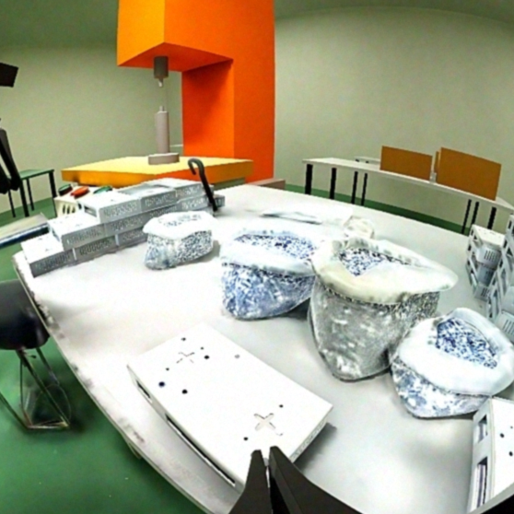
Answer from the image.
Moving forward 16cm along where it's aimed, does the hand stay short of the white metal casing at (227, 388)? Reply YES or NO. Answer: NO
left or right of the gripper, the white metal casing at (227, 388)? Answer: Left
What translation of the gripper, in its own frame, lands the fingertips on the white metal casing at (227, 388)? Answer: 1.7cm left, then 1.0cm down, then 7.6cm forward
